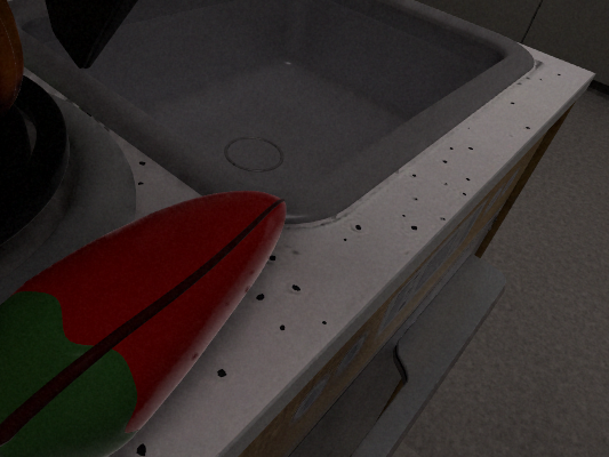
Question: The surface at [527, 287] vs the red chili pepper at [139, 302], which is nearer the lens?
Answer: red chili pepper at [139, 302]

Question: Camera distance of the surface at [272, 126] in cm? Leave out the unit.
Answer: 30.4

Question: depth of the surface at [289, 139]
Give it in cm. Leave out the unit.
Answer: 29.6

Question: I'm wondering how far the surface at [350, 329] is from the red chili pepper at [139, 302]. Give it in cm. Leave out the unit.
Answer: 6.0

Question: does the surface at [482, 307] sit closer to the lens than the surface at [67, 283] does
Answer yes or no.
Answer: no

